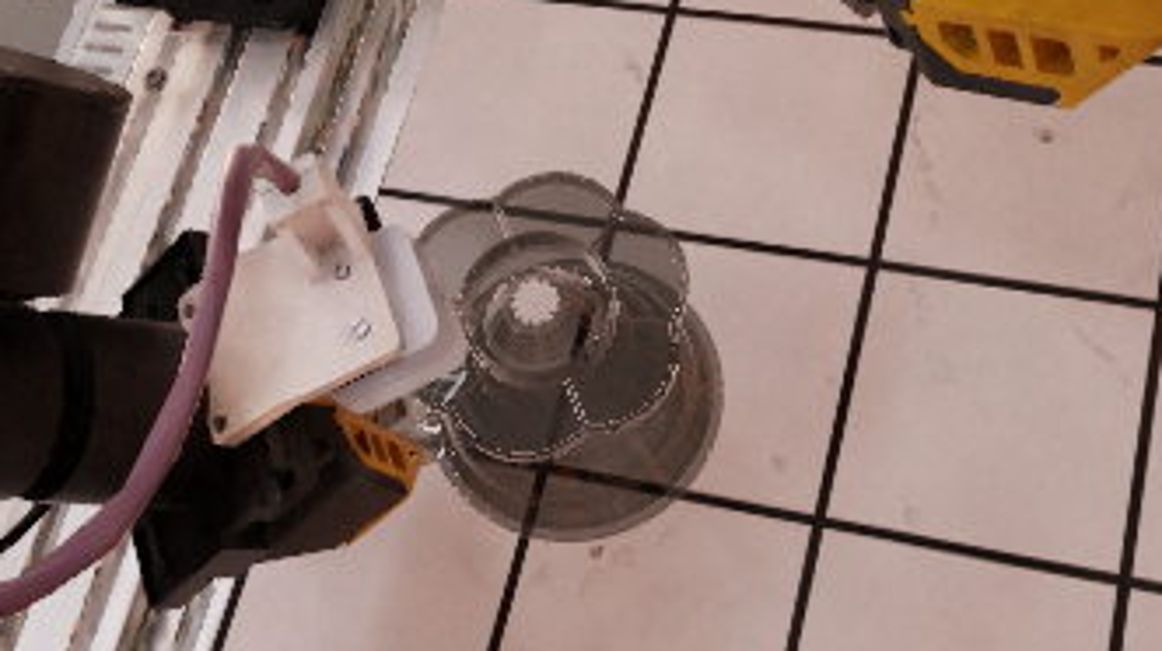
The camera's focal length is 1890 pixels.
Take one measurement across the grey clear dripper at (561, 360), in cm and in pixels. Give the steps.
Actual size ≈ 12.4 cm
Opposite edges: (518, 533), (605, 189)
Size in pixels = √((605 - 518)² + (533 - 189)²) = 355 px
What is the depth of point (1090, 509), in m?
0.63
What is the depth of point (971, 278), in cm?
67.7
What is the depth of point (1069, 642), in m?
0.61
